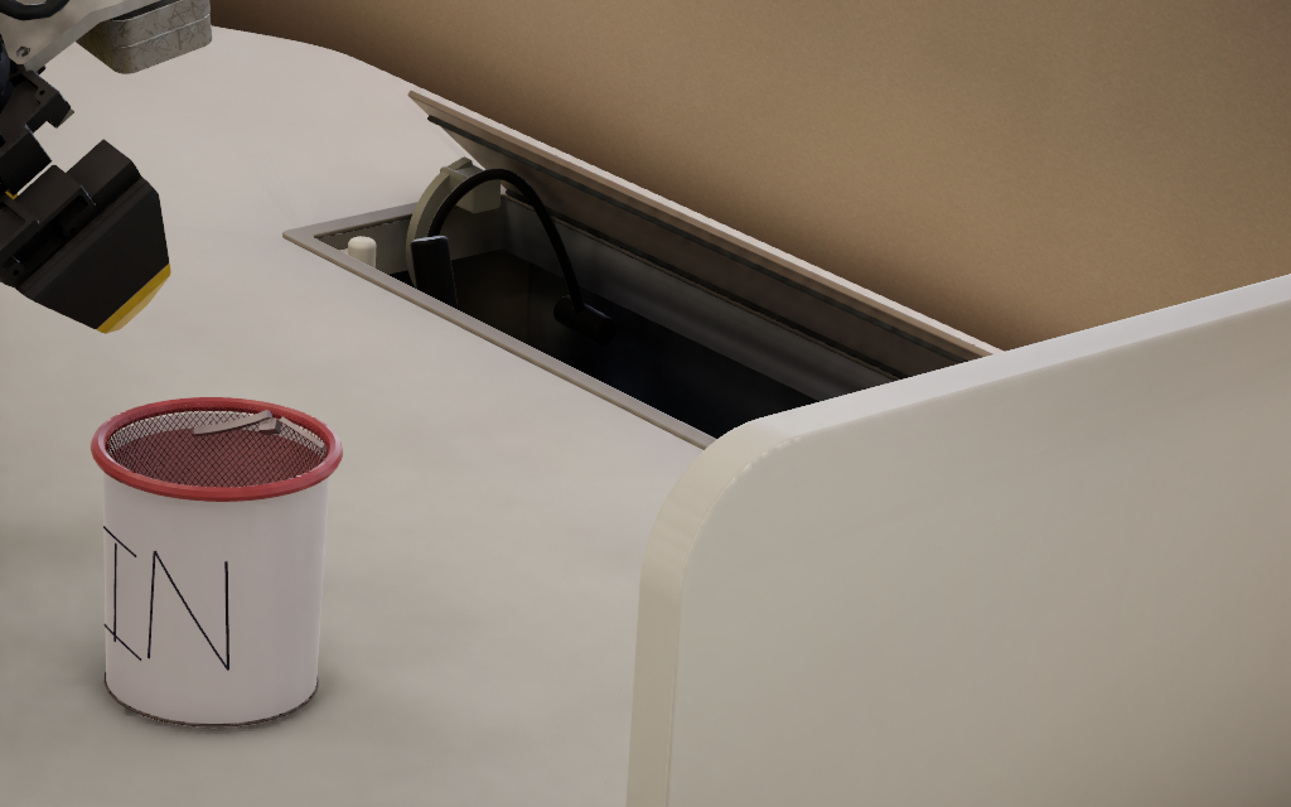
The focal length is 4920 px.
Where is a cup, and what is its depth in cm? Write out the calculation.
Position in the image: (225, 497)
Endpoints: (216, 397), (216, 727)
Span in the image = 727 - 397 = 330 px
Physical span: about 12.8 cm
Distance from the camera = focal length * physical span / span in the image = 4920 * 12.8 / 330 = 190.8 cm
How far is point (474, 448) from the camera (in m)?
2.08
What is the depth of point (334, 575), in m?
1.94
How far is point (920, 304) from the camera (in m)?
2.29
